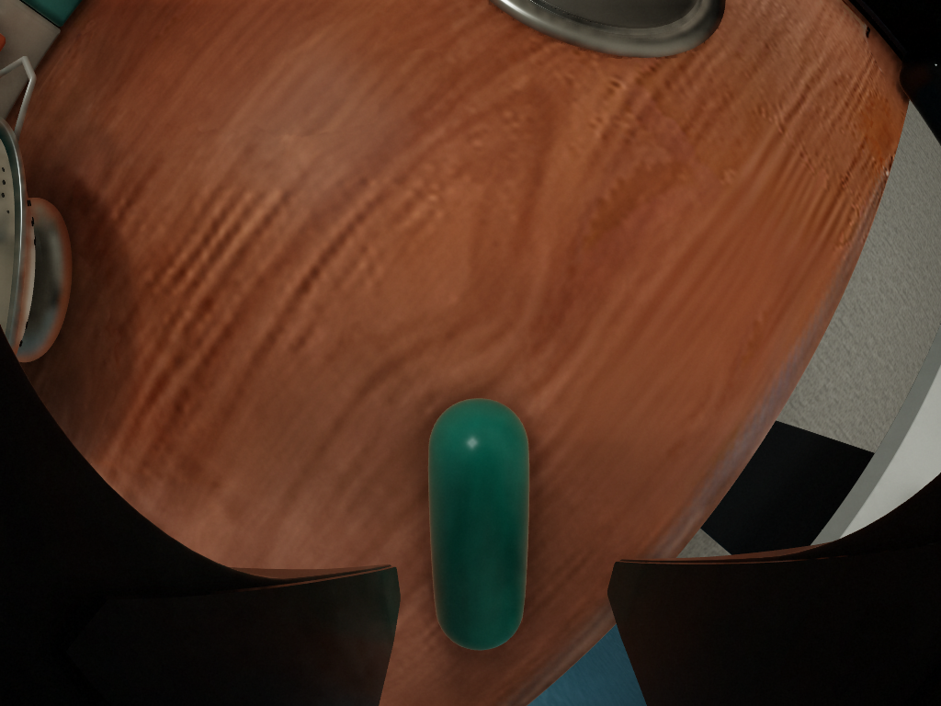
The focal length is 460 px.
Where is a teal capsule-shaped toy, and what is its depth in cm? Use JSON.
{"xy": [465, 495], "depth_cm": 10.0}
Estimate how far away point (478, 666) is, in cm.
13.1
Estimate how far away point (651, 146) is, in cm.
12.1
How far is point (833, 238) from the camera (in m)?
0.125
